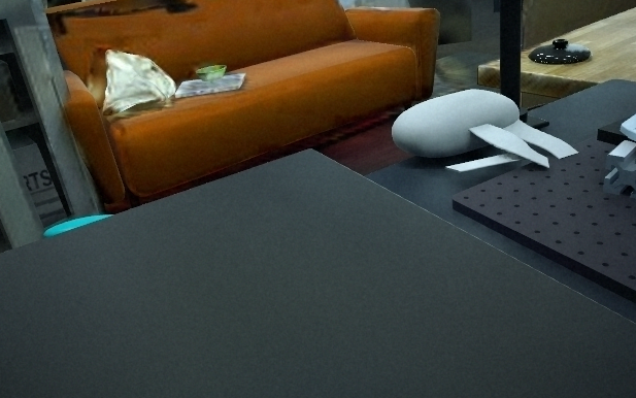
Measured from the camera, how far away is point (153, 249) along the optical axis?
49.0 cm

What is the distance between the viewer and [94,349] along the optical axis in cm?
38.1

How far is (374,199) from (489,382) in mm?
231

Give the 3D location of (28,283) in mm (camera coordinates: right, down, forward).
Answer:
(-235, 68, 468)

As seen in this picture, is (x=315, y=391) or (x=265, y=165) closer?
(x=315, y=391)

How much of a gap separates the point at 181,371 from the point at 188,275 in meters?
0.107

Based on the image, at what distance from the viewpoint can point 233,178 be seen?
1.967ft

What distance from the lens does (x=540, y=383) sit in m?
0.305

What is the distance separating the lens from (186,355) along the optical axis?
0.363m

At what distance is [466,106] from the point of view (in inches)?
29.72

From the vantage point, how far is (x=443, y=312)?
366mm

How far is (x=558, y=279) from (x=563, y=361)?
0.223 metres

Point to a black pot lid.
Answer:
[542,56]

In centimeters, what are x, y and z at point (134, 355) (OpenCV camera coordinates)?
(-11.8, 10.0, 37.0)

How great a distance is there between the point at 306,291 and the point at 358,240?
72mm

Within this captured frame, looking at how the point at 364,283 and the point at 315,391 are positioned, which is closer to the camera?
the point at 315,391

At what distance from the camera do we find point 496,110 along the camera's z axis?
761 mm

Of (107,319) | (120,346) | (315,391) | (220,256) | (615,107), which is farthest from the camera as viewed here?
(615,107)
